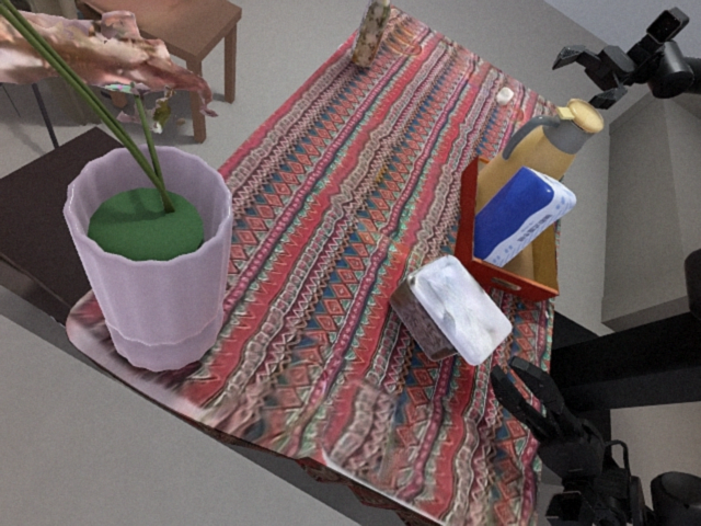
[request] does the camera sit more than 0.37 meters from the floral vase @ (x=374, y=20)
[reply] yes
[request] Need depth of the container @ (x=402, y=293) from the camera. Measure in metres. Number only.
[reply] 0.611
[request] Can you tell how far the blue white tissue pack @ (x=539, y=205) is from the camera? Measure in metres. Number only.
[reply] 0.592
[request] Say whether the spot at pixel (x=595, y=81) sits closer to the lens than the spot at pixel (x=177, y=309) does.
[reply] no
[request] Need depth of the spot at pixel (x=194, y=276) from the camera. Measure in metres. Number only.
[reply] 0.337
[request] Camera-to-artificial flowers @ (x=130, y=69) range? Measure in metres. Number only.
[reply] 0.358
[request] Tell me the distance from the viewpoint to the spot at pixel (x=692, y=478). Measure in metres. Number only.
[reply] 0.483
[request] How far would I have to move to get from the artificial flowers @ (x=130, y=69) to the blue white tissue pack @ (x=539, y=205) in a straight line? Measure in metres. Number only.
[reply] 0.605
